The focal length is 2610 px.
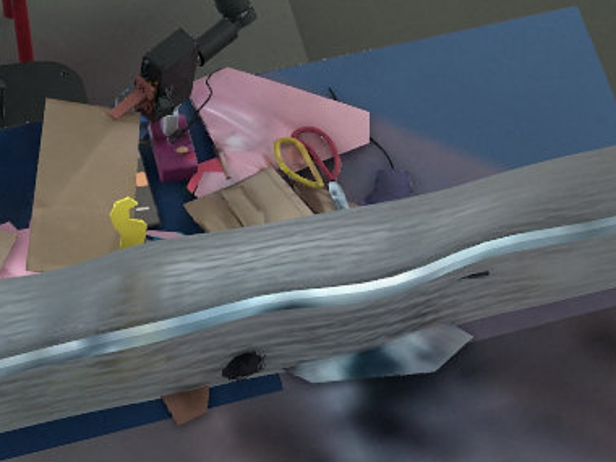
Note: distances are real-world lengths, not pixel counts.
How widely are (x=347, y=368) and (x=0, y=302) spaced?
2.281ft

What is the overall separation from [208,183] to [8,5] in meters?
1.410

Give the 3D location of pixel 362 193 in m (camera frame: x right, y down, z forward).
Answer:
(0.092, -0.063, 4.415)

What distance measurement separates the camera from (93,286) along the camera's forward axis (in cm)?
376.3

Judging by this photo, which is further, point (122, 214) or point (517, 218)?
point (517, 218)

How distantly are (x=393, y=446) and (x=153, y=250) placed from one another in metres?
0.597

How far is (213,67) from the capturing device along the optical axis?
5.656 metres

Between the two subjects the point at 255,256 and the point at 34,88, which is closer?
the point at 255,256

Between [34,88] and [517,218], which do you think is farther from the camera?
[34,88]

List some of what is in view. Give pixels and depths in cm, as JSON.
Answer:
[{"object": "pink paper sheet", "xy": [247, 130], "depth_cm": 444.6}]

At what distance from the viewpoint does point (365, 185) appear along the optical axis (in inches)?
174.26

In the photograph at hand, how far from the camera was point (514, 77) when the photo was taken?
15.143ft

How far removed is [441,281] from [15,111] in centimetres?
130.4

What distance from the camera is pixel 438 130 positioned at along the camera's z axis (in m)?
4.520

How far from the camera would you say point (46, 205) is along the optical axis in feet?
13.184

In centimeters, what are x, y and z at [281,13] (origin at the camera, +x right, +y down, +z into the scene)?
(-5.9, -48.1, 577.4)

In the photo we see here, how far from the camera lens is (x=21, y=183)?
4.346 m

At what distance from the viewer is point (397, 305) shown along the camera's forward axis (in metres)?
4.115
